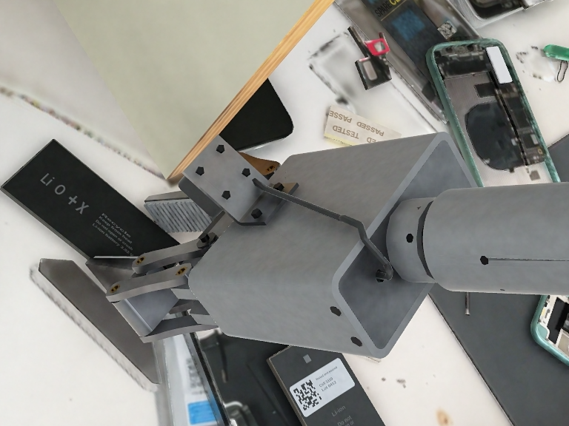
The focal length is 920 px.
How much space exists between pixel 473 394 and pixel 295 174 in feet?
0.804

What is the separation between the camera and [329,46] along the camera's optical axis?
646 millimetres

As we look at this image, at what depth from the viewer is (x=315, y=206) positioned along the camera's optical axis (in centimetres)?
38.0

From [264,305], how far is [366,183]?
67mm

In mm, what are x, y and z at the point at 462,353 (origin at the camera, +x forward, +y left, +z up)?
(604, -118, -93)

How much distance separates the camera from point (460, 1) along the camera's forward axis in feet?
2.317

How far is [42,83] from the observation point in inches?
21.43

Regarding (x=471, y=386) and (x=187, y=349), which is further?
(x=471, y=386)

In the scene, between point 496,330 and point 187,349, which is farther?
point 496,330

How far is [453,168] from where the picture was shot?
15.41 inches

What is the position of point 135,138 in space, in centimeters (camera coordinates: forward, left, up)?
(55.7, 9.1, 4.5)

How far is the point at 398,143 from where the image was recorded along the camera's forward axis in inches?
15.66

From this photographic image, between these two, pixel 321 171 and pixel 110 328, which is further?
pixel 110 328

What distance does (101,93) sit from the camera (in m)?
0.558

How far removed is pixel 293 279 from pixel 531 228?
0.095 meters

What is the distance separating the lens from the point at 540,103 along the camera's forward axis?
715 millimetres

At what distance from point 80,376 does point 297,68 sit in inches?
10.19

